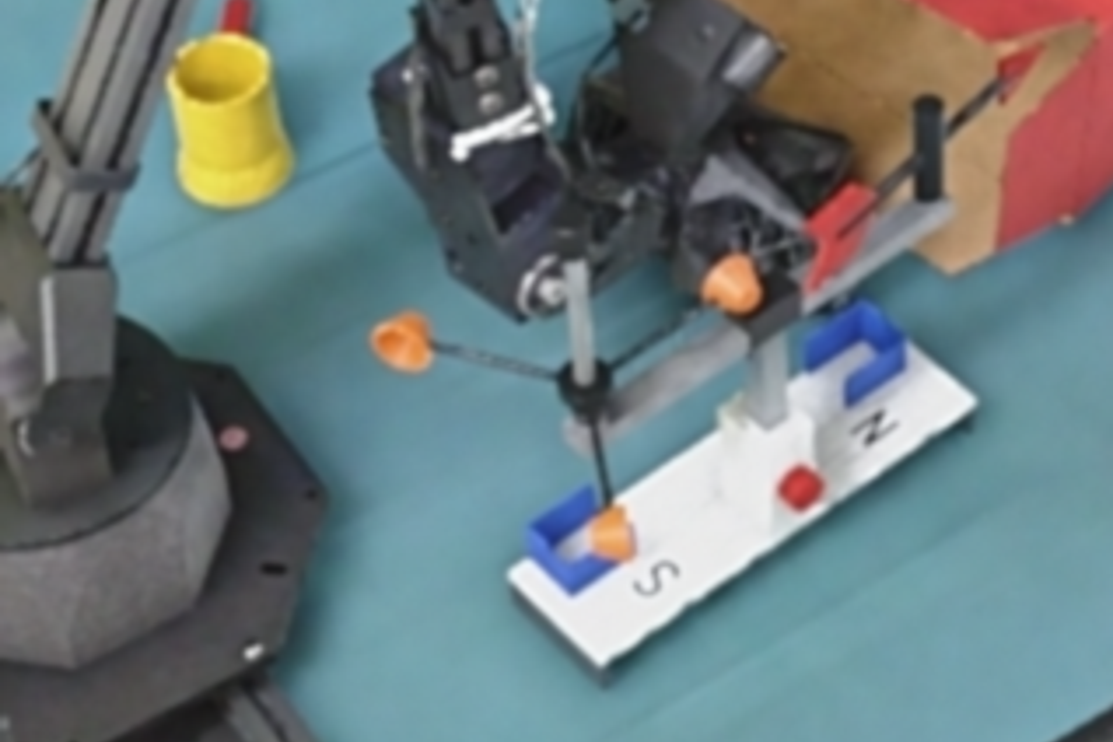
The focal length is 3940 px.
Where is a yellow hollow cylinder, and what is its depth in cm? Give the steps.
Location: (222, 85)
Edges: (204, 38), (245, 202)
Span in the image = √((245 − 204)² + (202 − 38)²) = 169 px
Real span ≈ 7.7 cm
Depth = focal length × real span / span in the image = 3940 × 7.7 / 169 = 179.5 cm
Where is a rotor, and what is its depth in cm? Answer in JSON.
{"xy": [586, 376], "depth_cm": 149.8}
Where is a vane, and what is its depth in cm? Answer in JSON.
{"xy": [838, 239], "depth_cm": 155.6}
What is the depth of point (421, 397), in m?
1.722
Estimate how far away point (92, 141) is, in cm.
146.1
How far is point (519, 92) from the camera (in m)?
1.553
